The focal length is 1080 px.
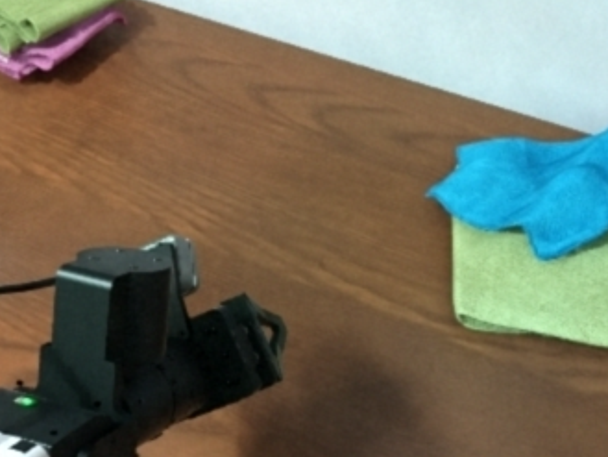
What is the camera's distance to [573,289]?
983 millimetres

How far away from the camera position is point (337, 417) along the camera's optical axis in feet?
3.010

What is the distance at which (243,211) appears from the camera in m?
1.134

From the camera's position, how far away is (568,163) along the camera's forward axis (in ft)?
3.606

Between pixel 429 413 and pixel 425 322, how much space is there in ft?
0.351

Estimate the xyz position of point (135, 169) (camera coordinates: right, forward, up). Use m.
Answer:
(-0.178, 1.203, 0.063)

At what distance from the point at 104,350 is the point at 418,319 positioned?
1.369 feet

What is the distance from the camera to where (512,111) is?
1.226 meters

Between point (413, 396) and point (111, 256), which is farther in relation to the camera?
point (413, 396)

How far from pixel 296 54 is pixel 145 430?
2.484 feet

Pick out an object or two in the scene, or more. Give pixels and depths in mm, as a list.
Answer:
- folded green cloth [10, 12]: 1306 mm
- blue cloth [573, 195]: 1038 mm

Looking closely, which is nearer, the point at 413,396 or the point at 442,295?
the point at 413,396

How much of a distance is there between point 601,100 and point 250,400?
1.679 feet

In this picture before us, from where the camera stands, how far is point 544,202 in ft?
3.403

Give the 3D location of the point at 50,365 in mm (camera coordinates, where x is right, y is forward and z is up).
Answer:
(-147, 656, -81)

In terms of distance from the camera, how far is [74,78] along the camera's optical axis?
1347mm

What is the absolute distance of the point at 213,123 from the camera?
1256 millimetres

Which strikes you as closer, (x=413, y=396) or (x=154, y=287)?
(x=154, y=287)
